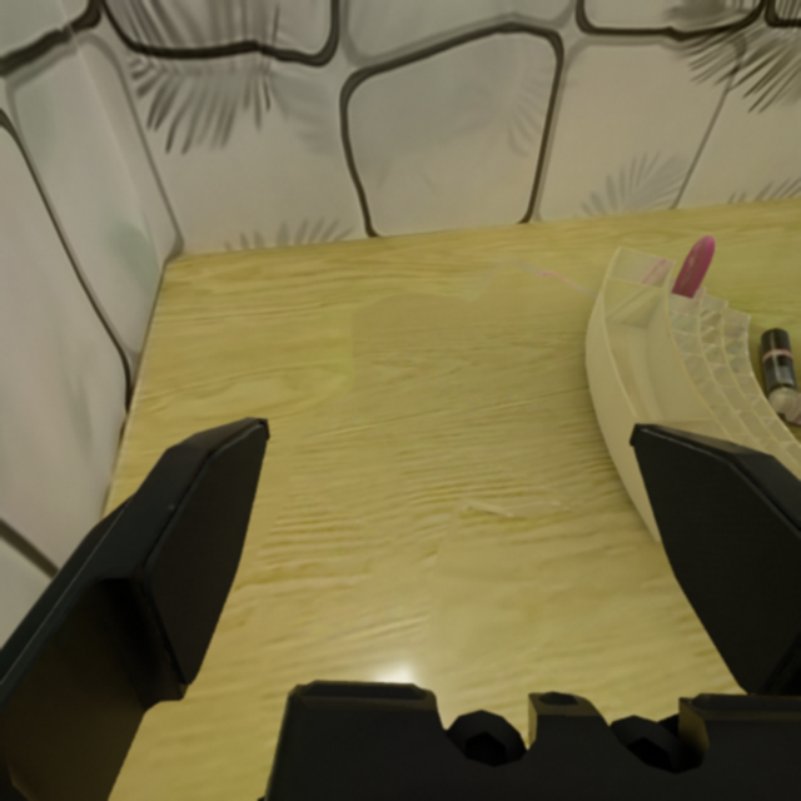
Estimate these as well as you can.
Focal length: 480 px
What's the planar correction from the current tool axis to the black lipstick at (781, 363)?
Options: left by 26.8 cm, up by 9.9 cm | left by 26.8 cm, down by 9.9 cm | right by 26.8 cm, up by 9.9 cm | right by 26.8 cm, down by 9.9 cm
right by 26.8 cm, down by 9.9 cm
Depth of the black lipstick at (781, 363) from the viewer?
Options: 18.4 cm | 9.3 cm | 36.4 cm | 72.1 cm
36.4 cm
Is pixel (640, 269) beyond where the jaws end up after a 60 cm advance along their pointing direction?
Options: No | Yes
No
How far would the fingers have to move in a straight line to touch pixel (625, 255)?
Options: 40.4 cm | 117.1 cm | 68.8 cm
40.4 cm
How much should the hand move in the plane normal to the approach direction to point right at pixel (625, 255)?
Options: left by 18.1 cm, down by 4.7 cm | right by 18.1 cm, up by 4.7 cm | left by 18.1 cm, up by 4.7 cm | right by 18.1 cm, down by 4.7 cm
right by 18.1 cm, down by 4.7 cm
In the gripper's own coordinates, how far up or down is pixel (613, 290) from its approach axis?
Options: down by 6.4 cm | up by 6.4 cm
down by 6.4 cm
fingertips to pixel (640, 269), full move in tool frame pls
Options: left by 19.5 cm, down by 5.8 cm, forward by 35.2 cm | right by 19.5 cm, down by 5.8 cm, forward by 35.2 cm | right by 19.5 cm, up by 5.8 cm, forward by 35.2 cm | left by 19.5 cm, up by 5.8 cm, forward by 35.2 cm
right by 19.5 cm, down by 5.8 cm, forward by 35.2 cm
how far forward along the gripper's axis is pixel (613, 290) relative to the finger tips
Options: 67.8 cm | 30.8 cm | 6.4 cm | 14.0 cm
30.8 cm
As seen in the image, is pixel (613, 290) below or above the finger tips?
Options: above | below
above
